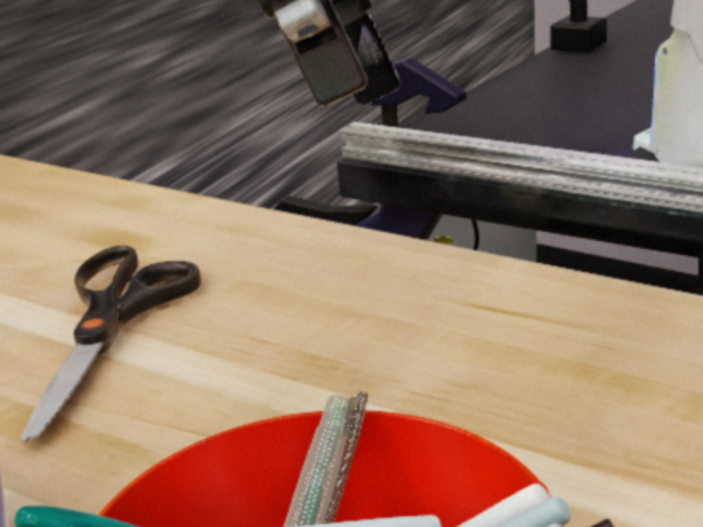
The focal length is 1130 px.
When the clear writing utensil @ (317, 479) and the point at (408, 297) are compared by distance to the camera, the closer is the clear writing utensil @ (317, 479).
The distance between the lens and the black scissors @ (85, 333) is 59.7 cm.
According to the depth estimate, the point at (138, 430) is 53.2 cm from the camera.
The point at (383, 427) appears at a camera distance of 37.5 cm.
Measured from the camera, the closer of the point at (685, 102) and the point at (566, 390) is the point at (566, 390).
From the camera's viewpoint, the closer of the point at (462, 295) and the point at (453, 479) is the point at (453, 479).
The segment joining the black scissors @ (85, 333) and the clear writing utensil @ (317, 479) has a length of 27.6 cm.
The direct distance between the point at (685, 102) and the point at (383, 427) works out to 55.4 cm.
